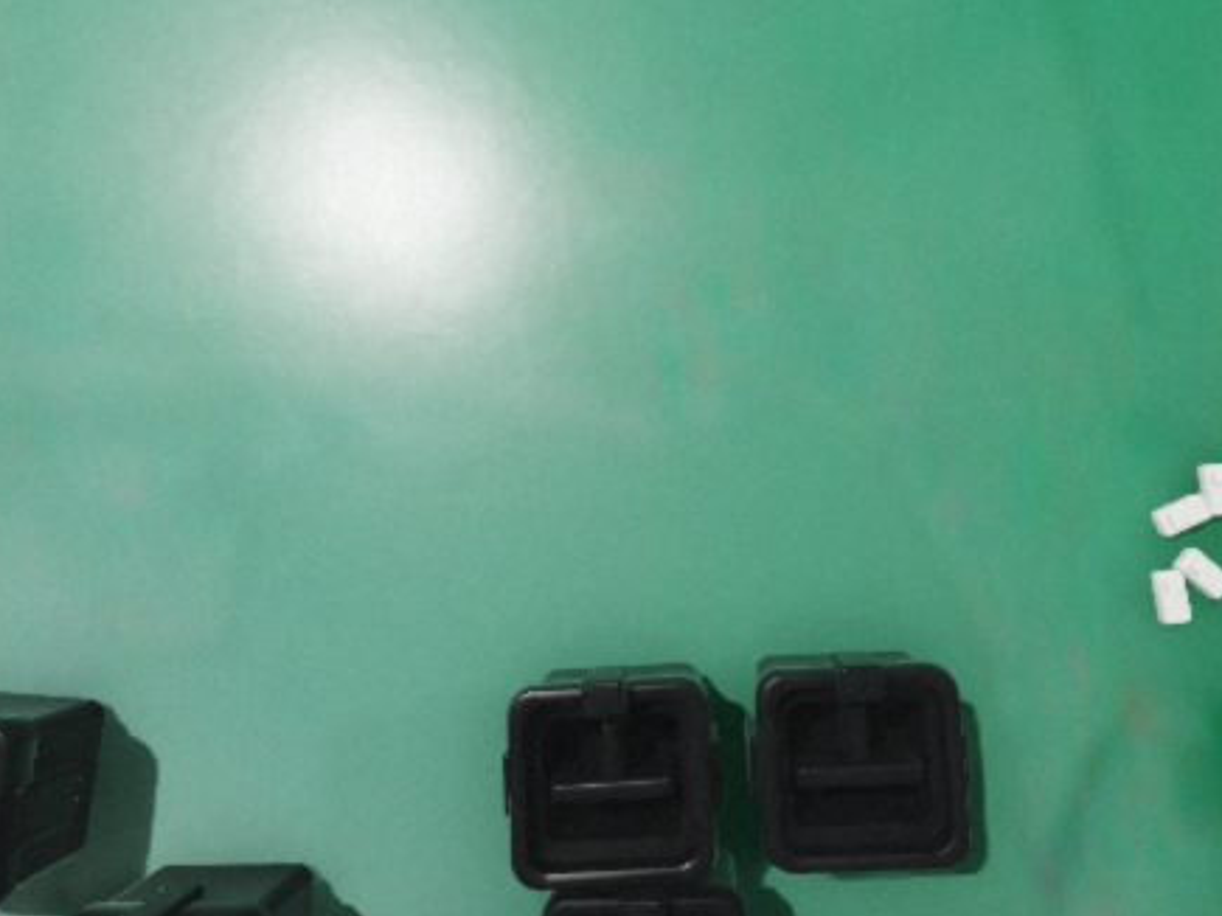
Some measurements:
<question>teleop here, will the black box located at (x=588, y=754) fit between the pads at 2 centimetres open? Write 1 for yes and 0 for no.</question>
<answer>0</answer>
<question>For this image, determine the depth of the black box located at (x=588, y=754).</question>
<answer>roughly 0.143 metres</answer>
